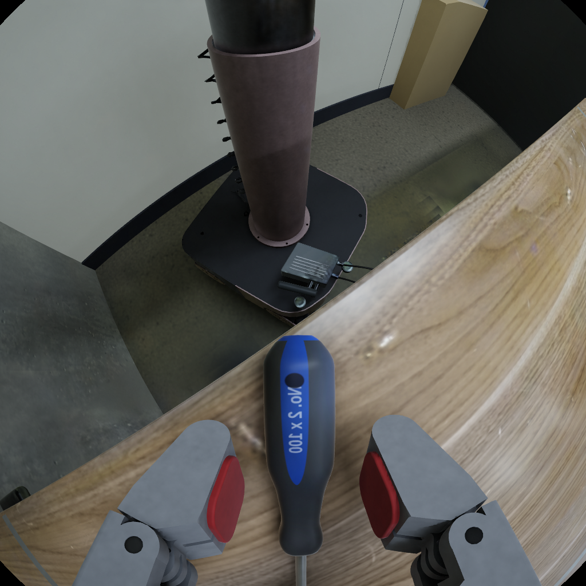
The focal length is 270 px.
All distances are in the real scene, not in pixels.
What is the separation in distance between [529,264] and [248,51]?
14.31 inches

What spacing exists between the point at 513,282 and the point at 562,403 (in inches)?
4.33

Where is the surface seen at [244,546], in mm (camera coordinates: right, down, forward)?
(-29, 149, 110)

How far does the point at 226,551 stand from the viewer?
0.11 m

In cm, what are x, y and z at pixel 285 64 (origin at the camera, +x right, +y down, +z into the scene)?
(-1.0, -28.1, 25.5)

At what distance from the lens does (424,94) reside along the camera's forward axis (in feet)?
3.97

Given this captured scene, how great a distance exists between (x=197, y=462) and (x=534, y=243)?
253 millimetres

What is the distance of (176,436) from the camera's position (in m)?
0.13

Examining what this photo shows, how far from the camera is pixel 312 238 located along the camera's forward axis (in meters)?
0.82

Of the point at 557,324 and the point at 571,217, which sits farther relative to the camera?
the point at 571,217

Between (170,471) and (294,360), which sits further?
(294,360)

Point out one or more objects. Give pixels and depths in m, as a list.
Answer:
- screwdriver (303,418): 0.099 m

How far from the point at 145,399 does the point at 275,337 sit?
56.1 cm

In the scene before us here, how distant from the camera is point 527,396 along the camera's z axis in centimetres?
12.8

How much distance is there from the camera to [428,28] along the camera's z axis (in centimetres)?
73.5

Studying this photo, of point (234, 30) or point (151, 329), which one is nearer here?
point (234, 30)

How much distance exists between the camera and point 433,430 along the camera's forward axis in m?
0.13

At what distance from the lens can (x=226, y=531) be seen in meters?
0.07
